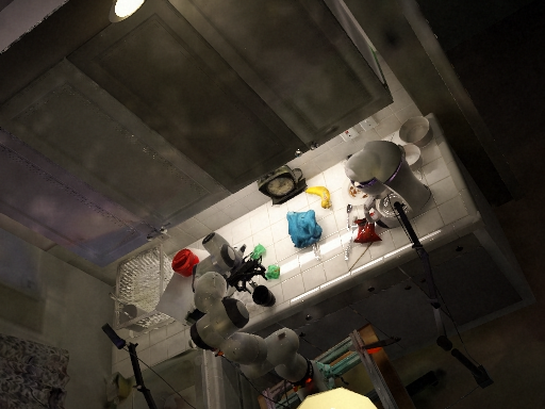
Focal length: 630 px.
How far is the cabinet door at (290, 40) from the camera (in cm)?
213.3
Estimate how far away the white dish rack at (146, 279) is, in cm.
323.3
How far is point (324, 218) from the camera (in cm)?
291.4
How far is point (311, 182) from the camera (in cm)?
307.2
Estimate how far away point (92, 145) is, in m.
2.291
